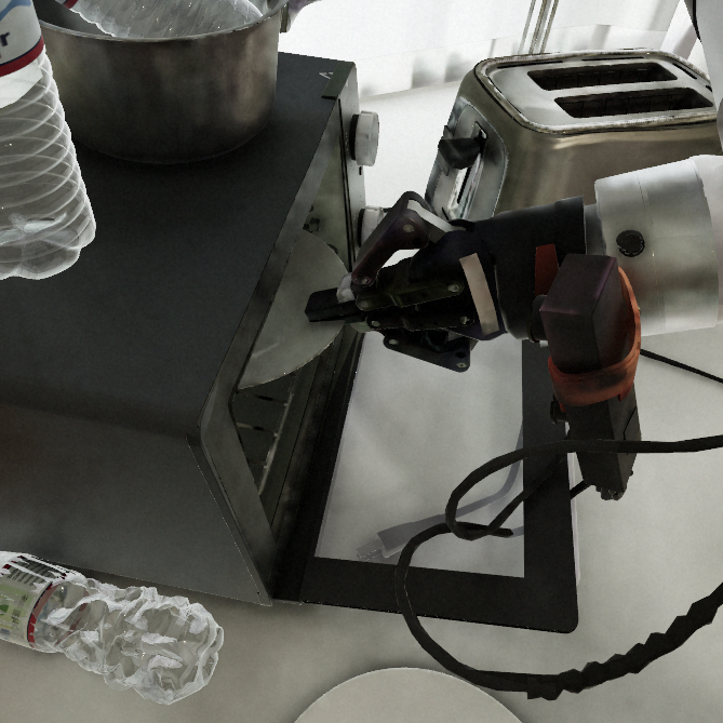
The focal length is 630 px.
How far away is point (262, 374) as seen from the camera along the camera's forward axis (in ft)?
1.216

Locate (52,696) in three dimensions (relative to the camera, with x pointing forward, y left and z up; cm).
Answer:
(36.3, 17.8, -19.2)

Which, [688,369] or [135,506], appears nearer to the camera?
[135,506]

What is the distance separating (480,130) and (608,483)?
1.059 ft

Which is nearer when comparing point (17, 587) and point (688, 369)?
point (17, 587)

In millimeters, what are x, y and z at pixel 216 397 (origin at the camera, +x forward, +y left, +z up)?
(267, 61, -15)

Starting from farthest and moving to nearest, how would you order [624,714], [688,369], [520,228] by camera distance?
1. [688,369]
2. [624,714]
3. [520,228]

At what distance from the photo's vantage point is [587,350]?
262 mm

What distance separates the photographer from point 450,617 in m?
0.356

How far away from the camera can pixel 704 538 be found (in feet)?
1.506

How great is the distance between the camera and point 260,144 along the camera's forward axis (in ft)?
1.275

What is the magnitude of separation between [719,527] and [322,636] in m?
0.298

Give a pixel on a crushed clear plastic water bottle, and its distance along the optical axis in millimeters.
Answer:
(21,604), 349 millimeters

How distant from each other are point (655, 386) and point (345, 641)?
34.4 centimetres

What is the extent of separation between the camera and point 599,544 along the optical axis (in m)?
0.450

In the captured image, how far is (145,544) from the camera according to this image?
344 millimetres

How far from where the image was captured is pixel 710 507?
477mm

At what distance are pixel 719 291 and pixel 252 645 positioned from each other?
32.7 cm
